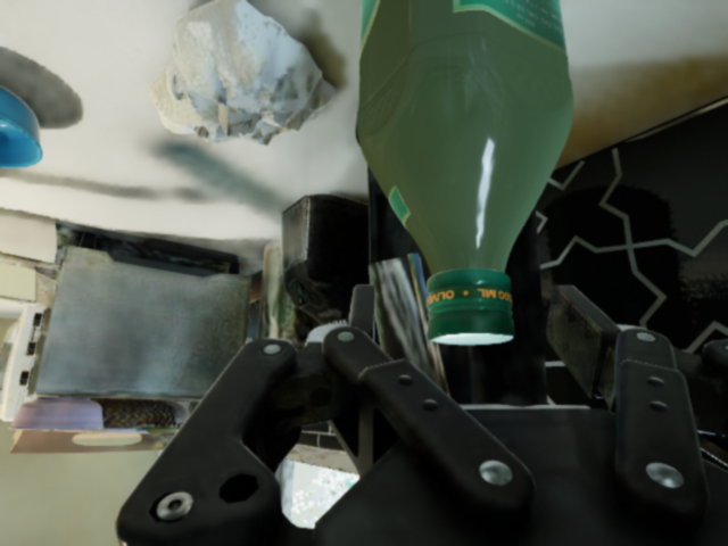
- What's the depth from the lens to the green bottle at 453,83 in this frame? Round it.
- 15cm.
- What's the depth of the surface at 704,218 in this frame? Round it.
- 39cm.
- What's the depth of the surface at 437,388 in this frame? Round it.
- 9cm.
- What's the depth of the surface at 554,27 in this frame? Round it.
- 18cm.
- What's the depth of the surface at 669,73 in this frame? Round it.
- 37cm.
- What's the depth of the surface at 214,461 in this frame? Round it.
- 8cm.
